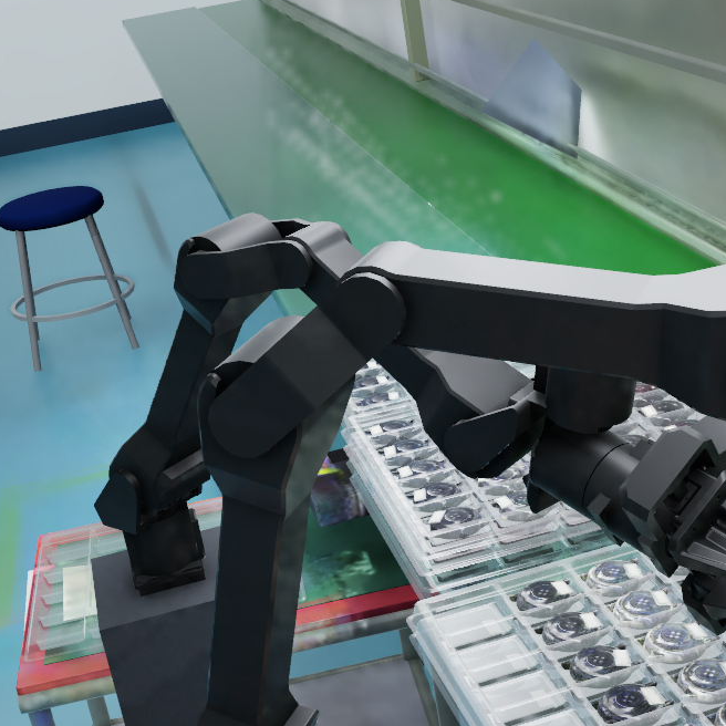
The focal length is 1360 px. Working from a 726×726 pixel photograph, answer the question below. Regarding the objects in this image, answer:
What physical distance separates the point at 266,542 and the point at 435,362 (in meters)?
0.269

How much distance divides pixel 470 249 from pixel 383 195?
420 millimetres

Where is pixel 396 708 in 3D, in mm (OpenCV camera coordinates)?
(48, 489, 1912)

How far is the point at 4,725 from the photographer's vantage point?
7.900 ft

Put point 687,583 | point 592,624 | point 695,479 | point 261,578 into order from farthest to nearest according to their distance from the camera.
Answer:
point 592,624
point 687,583
point 695,479
point 261,578

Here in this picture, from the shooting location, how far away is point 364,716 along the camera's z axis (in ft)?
6.257

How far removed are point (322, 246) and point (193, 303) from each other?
13.1 cm

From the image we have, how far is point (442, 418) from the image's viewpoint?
0.927m

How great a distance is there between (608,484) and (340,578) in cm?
82.3

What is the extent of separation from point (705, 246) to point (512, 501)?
862 mm

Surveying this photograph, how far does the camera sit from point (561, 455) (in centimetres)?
88.1

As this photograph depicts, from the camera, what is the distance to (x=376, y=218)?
2303mm

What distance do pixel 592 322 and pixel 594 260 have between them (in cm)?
139.5

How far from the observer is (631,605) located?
1.039m

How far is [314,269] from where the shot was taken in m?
0.967

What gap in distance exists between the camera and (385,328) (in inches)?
24.20

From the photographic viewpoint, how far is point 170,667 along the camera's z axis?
123.2 cm

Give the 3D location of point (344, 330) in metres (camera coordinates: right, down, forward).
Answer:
(-0.008, -0.015, 0.624)

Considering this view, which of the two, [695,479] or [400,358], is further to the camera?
[400,358]

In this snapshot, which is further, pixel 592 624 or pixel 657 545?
pixel 592 624

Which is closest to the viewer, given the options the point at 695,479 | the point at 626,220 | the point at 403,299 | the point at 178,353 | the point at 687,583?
the point at 403,299

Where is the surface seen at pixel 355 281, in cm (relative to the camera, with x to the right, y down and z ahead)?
(-0.3, -3.7, 61.1)

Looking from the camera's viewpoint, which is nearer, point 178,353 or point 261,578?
point 261,578
